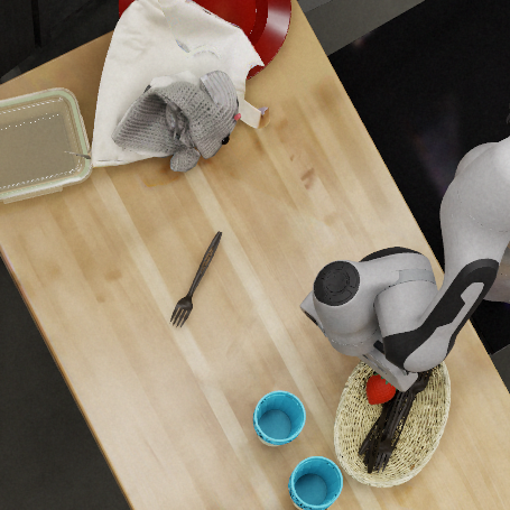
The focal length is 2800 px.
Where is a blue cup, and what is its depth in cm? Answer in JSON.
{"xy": [286, 414], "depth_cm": 425.0}
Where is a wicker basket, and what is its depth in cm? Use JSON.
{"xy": [341, 434], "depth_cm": 425.6}
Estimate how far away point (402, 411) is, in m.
4.276
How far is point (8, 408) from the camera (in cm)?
523.1
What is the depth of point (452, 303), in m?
3.931
